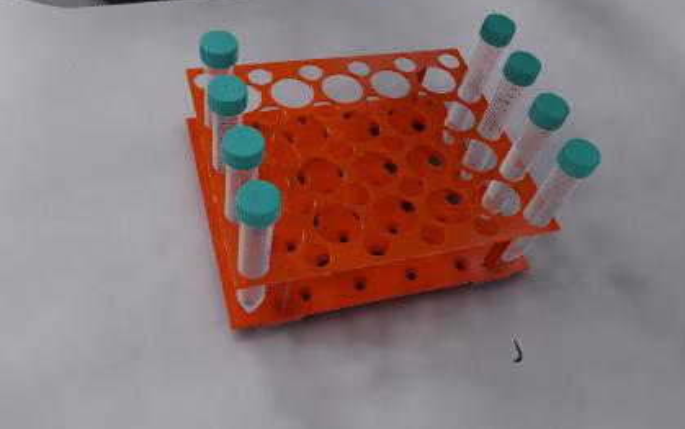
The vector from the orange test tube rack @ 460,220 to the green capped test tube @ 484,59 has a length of 11 cm.
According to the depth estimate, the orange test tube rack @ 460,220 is 44 cm from the camera.
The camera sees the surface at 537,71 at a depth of 38 cm.
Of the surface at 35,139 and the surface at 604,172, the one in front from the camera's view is the surface at 35,139.
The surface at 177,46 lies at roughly 51 cm from the camera.
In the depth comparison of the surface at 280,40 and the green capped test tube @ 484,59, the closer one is the green capped test tube @ 484,59.
